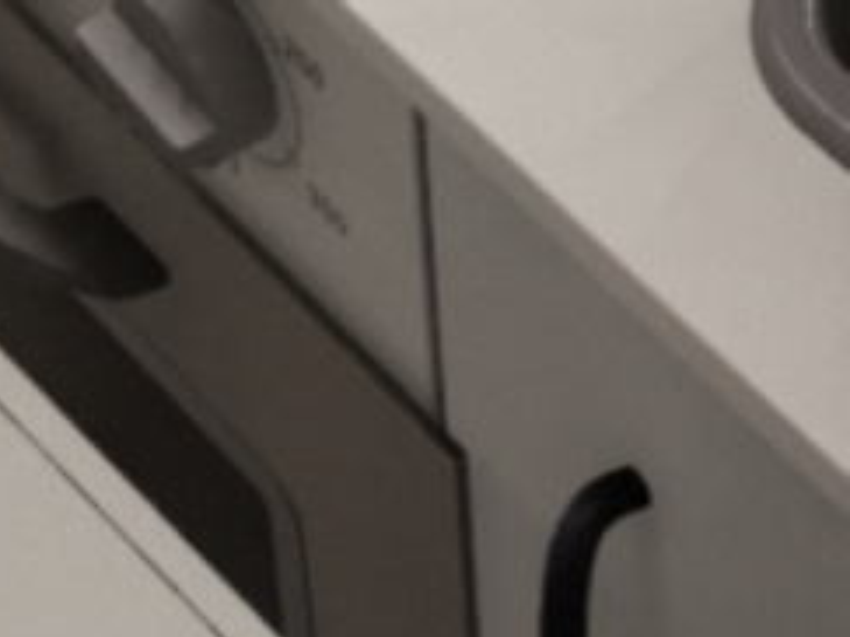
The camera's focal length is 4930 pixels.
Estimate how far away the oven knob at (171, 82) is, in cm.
98.6
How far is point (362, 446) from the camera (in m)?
1.002
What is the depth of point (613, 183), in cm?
85.4
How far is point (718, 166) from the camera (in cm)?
85.4
